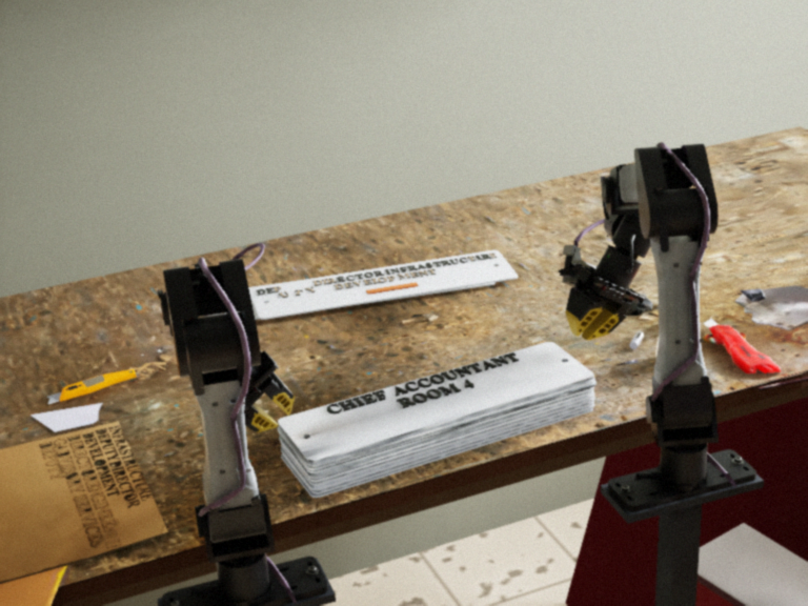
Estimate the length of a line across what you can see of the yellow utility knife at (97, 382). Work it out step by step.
Actual size ~ 14.1 cm
Opposite edges: (49, 399), (134, 370)
Apparent size = sqrt((134 - 49)**2 + (399 - 370)**2) = 90 px
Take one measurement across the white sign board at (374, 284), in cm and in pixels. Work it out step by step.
Actual size ~ 47.3 cm
Opposite edges: (254, 304), (509, 263)
Apparent size = sqrt((509 - 254)**2 + (304 - 263)**2) = 258 px
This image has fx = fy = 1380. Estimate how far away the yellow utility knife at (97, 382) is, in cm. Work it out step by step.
Distance from the camera = focal length * actual size / apparent size = 1380 * 14.1 / 90 = 216.2 cm
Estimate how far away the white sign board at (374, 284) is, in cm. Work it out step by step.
Distance from the camera = focal length * actual size / apparent size = 1380 * 47.3 / 258 = 253.0 cm
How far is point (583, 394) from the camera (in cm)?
206.7
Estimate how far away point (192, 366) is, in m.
1.514
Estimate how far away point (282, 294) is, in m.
2.460
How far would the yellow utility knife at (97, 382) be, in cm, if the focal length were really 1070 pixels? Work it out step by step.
Distance from the camera = focal length * actual size / apparent size = 1070 * 14.1 / 90 = 167.6 cm
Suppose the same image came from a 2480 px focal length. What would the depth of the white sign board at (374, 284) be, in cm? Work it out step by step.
Distance from the camera = focal length * actual size / apparent size = 2480 * 47.3 / 258 = 454.7 cm
